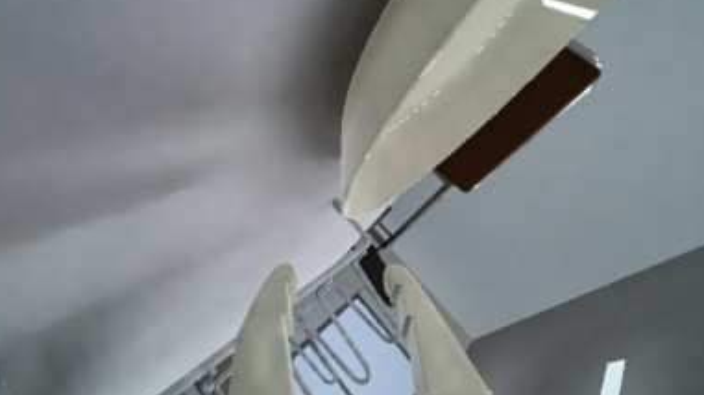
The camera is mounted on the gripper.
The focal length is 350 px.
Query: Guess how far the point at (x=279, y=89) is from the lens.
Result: That's 102 mm.
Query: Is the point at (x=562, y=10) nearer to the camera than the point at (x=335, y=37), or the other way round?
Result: The point at (x=335, y=37) is closer.
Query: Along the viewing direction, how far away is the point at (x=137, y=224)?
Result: About 105 mm from the camera.
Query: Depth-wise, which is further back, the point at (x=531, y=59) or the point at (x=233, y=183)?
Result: The point at (x=531, y=59) sits farther back.
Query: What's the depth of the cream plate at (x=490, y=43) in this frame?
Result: 211 mm, roughly.
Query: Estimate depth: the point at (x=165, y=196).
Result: About 104 mm from the camera.
